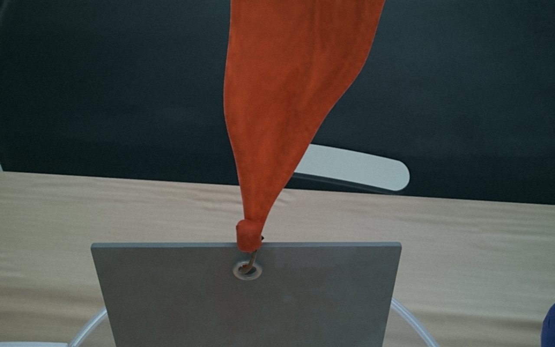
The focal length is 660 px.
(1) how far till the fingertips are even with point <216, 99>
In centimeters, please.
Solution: 33.6 centimeters
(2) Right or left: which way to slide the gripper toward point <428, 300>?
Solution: right
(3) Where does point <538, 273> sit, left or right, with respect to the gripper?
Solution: right
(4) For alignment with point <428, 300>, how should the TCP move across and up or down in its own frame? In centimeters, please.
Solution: right by 6.4 centimeters and down by 7.9 centimeters
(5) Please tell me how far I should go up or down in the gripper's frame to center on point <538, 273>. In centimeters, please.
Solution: down by 7.3 centimeters
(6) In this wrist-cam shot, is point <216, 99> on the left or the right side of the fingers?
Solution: left
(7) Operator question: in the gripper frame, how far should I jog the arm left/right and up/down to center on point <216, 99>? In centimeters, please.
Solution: left by 3.8 centimeters and down by 3.0 centimeters
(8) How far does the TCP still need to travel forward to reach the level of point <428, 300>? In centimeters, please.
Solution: 15.3 centimeters
